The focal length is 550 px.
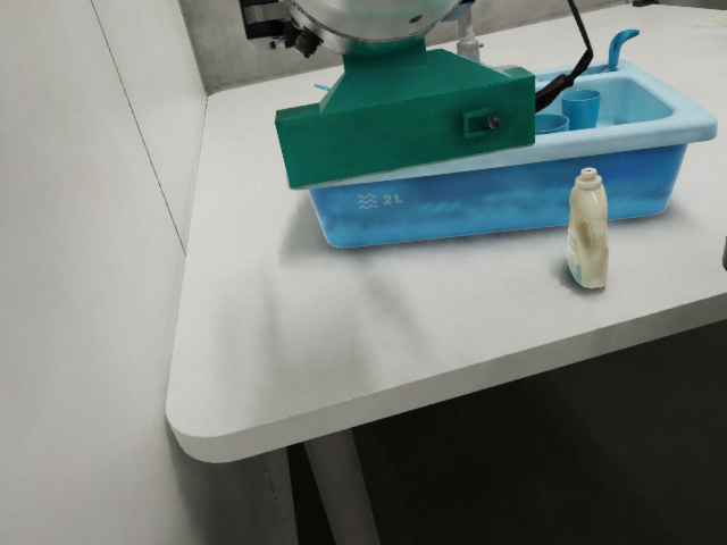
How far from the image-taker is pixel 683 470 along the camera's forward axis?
3.361ft

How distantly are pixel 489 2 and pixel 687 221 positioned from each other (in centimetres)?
115.3

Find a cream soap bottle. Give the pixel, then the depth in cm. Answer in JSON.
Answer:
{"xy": [587, 274], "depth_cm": 44.5}

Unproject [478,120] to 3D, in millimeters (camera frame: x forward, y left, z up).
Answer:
(280, -58, 77)

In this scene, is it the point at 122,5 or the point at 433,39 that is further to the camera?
the point at 433,39

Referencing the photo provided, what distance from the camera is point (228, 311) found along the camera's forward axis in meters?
0.518

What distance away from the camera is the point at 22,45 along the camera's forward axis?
326 millimetres

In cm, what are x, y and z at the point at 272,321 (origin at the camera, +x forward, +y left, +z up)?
(49.2, 8.1, -4.4)

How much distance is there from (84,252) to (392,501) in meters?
0.888

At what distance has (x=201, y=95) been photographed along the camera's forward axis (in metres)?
1.276

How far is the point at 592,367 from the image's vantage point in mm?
1285

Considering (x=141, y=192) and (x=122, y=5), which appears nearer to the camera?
(x=141, y=192)

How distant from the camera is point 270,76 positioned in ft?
4.718

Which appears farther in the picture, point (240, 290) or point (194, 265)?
point (194, 265)

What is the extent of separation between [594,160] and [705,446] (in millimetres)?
837

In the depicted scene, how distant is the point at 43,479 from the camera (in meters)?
0.235

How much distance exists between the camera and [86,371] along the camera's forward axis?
0.997 feet

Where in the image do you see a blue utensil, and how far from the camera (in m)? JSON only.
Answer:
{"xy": [618, 43], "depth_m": 0.635}

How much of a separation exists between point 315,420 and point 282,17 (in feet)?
0.875
